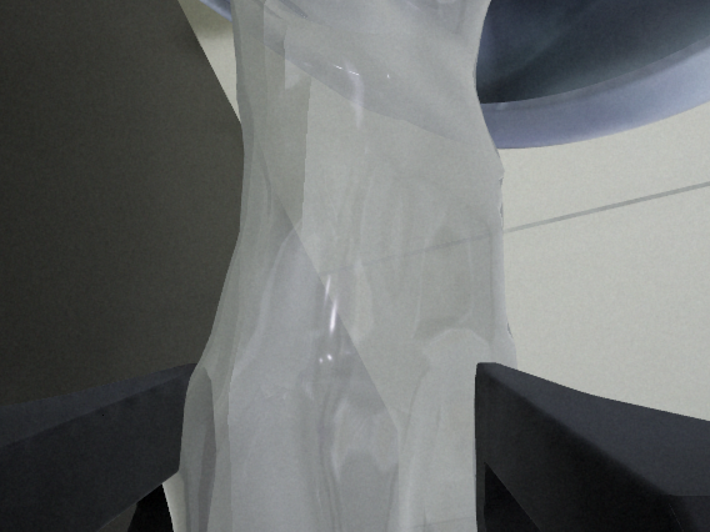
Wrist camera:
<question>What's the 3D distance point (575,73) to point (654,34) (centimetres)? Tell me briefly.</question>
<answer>I'd say 1.7 cm.</answer>
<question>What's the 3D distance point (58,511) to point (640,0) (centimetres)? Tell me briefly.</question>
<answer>I'd say 14.9 cm.</answer>
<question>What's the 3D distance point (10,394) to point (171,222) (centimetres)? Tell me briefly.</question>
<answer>I'd say 13.1 cm.</answer>
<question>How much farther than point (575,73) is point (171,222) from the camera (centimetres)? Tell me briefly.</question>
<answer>That's about 19.7 cm.</answer>
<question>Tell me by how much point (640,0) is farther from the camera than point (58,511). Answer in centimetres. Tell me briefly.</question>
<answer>About 11.3 cm further away.</answer>
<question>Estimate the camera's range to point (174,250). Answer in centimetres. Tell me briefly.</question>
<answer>About 38.2 cm.</answer>
